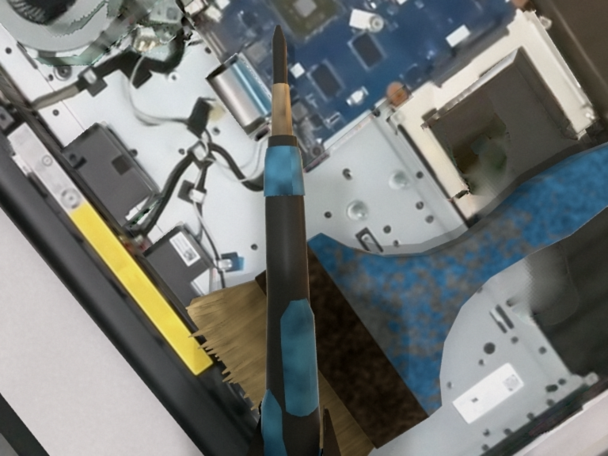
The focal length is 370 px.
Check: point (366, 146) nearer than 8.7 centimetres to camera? No.
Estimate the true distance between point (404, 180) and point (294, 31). 8.6 centimetres.
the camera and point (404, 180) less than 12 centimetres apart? No.
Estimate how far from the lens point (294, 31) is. 16.7 centimetres.
